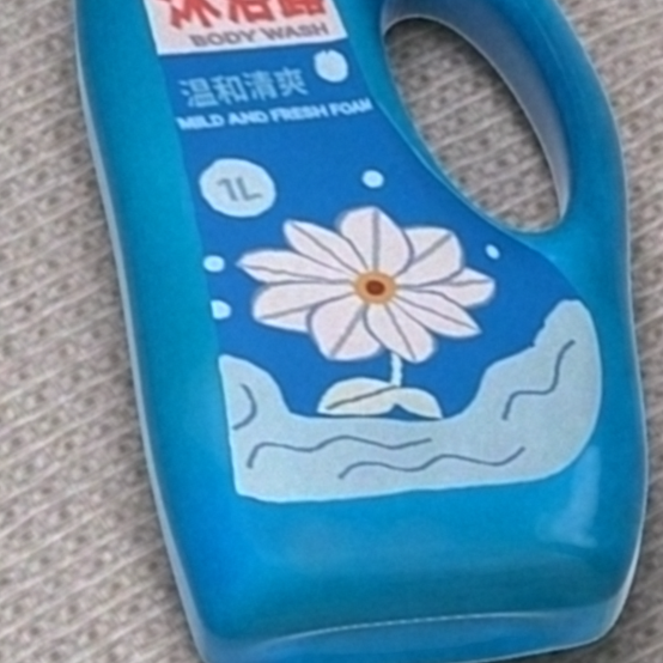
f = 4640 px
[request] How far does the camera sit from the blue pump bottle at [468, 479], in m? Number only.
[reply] 1.141
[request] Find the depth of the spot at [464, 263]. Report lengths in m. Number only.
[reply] 1.164
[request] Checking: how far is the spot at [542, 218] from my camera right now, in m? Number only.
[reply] 1.241
